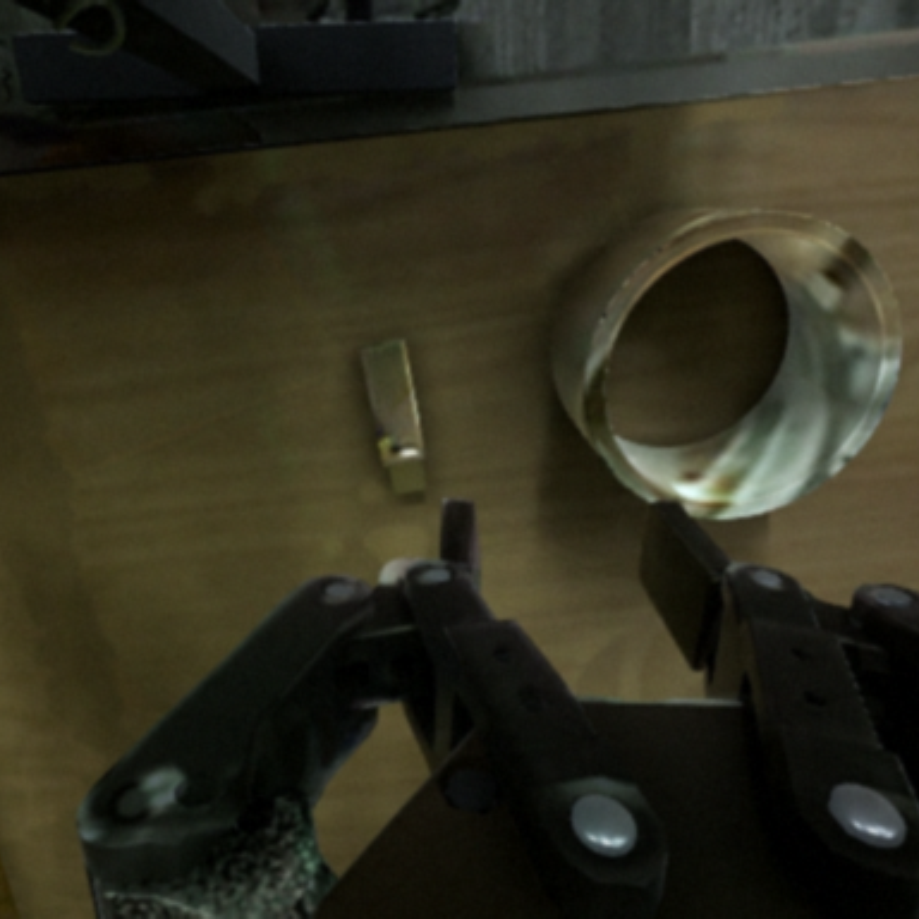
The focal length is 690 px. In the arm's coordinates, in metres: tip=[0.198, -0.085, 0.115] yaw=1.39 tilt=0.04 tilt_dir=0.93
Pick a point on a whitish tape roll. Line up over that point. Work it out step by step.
Whitish tape roll: pixel (822, 285)
Spot straight below the gripper: (505, 422)
Offset right in the image: about 0.089 m
Offset up in the image: about 0.052 m
Image right, in the arm's axes = (cos(yaw), sin(yaw)) = (cos(1.39), sin(1.39)) = (0.180, 0.984)
Image up, in the arm's axes = (-sin(yaw), cos(yaw)) = (-0.984, 0.180)
Move = offset right * image right + offset up * image up = 0.089 * (0.180, 0.984) + 0.052 * (-0.984, 0.180) = (-0.035, 0.097) m
Target = tip + move = (0.198, -0.085) + (-0.035, 0.097) = (0.163, 0.012) m
Length of the move = sqrt((-0.035)^2 + 0.097^2) = 0.103 m
Lined up already (within 0.02 m)? 0.103 >= 0.02, so no
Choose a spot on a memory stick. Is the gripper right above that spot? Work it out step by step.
Memory stick: pixel (396, 434)
Spot straight below the gripper: (505, 422)
Offset right in the image: about -0.040 m
Offset up in the image: about -0.001 m
Image right, in the arm's axes = (cos(yaw), sin(yaw)) = (cos(1.39), sin(1.39)) = (0.180, 0.984)
Image up, in the arm's axes = (-sin(yaw), cos(yaw)) = (-0.984, 0.180)
Move = offset right * image right + offset up * image up = -0.040 * (0.180, 0.984) + (-0.001) * (-0.984, 0.180) = (-0.006, -0.040) m
Target = tip + move = (0.198, -0.085) + (-0.006, -0.040) = (0.192, -0.125) m
Length of the move = sqrt((-0.006)^2 + (-0.040)^2) = 0.040 m
Lined up (within 0.02 m)? 0.040 >= 0.02, so no
